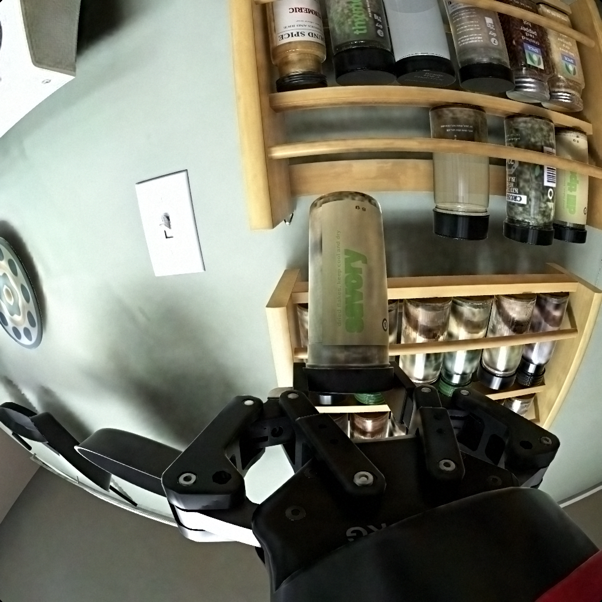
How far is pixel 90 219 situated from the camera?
0.30 metres

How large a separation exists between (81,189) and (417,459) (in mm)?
428

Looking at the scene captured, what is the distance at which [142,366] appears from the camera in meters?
0.39

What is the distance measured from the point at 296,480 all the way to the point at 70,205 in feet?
1.38

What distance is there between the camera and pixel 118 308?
1.156 feet

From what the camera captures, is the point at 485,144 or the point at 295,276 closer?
the point at 485,144

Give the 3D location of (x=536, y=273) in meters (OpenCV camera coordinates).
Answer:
(0.277, -0.033, 0.264)

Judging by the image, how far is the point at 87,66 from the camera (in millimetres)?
211

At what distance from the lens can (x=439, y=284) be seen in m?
0.23

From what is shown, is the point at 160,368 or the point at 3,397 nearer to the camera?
the point at 160,368

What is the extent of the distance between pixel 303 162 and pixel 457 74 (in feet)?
0.60

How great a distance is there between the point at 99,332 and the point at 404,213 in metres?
0.45

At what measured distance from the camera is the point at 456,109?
16.0cm

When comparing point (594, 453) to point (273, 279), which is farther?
point (594, 453)

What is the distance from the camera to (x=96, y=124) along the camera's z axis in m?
0.25

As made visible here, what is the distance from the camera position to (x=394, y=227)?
270mm

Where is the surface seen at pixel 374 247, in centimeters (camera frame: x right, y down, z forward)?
(3.9, -2.8, 14.9)

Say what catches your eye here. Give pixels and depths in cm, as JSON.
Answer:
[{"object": "small jar", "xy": [357, 250], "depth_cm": 14.5}]
